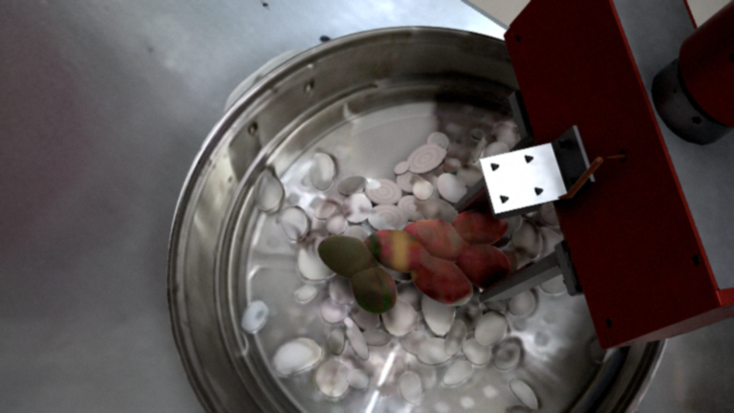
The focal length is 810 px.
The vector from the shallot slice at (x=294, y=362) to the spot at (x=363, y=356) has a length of 4 cm.
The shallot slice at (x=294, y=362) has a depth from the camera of 50 cm.
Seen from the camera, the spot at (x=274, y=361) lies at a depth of 50 cm.
